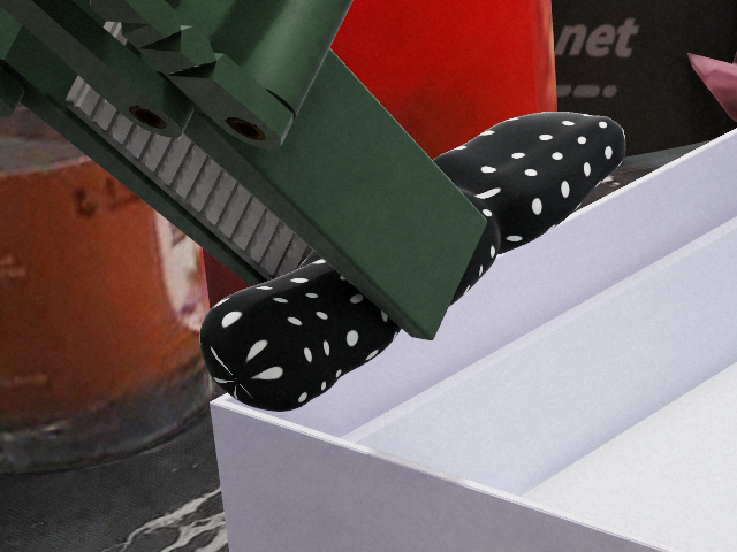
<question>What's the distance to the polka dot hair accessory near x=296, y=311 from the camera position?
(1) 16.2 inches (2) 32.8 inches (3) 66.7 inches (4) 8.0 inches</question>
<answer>1</answer>
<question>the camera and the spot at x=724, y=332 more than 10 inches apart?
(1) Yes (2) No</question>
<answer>1</answer>
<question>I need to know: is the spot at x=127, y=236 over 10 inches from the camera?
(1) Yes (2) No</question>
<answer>1</answer>
